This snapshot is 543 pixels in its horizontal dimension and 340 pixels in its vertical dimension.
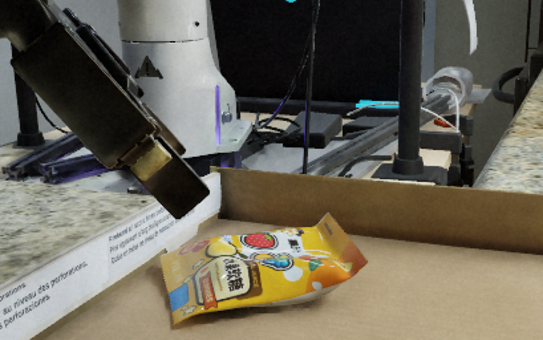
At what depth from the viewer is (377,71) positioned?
1.374 meters

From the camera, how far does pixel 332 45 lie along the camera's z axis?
1.383 meters

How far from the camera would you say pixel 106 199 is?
0.617 m

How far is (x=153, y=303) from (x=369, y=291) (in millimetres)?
121

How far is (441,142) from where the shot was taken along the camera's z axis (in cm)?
112.2

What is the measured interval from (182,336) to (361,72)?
108.2cm

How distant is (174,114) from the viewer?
90.0 cm

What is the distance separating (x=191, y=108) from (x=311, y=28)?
198 millimetres

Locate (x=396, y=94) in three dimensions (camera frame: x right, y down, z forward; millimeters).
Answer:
(237, -142, 1386)

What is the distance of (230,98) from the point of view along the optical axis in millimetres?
1011

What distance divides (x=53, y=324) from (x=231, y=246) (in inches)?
4.34

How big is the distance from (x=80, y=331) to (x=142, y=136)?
0.123 meters

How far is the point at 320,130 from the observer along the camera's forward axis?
110.3 centimetres

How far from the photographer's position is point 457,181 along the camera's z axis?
112.6 centimetres

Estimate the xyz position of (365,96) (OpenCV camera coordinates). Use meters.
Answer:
(0.183, -0.142, 1.412)

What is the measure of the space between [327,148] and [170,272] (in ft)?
2.249

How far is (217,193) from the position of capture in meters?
0.538

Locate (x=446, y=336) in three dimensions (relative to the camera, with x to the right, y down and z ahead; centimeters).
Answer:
(8.6, 8.2, 35.9)
